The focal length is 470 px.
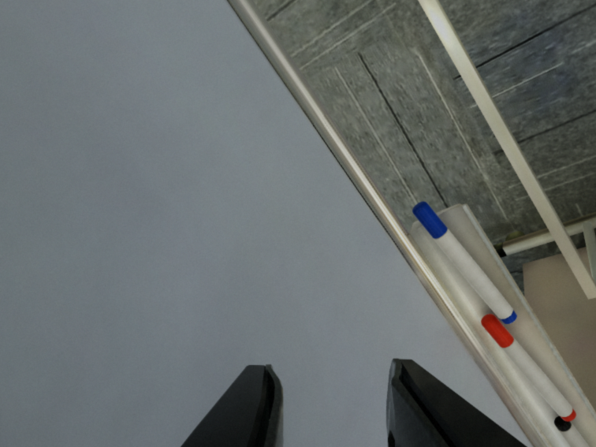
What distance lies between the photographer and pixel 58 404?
11.9cm

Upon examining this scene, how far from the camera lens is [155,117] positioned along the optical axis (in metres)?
0.179

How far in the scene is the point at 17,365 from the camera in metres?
0.116

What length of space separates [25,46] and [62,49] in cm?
1.2

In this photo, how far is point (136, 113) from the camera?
0.567ft

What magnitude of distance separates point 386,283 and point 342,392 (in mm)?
79

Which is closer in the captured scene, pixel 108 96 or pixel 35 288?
pixel 35 288

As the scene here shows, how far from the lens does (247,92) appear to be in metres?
0.229

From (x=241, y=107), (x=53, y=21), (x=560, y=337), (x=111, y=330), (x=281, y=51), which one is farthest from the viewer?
(x=560, y=337)

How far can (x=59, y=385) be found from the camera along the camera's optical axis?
0.121 meters

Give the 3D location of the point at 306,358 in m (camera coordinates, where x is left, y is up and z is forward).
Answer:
(-0.003, -0.055, 0.193)

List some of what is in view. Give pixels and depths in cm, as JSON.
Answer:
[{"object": "blue cap", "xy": [429, 221], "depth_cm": 28.4}, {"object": "white marker", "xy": [480, 282], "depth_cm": 29.2}, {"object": "red cap", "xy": [501, 340], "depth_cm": 31.0}]

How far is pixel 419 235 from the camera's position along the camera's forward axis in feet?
0.988

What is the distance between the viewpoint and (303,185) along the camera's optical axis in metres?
0.237

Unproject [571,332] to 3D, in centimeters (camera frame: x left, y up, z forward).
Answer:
(-51.4, -20.4, 88.1)

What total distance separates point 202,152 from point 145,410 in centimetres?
10.0

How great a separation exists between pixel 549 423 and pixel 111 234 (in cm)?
34.9

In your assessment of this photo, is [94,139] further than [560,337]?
No
